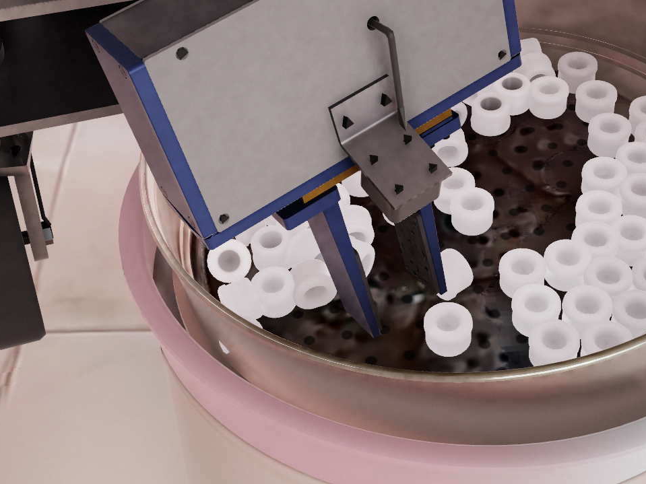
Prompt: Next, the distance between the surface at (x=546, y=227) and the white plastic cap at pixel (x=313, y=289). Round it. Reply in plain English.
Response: The white plastic cap at pixel (x=313, y=289) lies at a distance from the surface at (x=546, y=227) of about 0.13 metres.

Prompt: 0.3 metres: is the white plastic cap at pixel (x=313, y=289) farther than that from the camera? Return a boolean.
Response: True

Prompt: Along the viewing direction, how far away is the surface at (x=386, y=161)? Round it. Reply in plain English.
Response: The surface at (x=386, y=161) has a depth from the camera of 0.37 metres.

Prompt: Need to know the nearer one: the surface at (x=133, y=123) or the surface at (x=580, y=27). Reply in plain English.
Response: Out of the surface at (x=133, y=123) and the surface at (x=580, y=27), closest to the camera is the surface at (x=133, y=123).

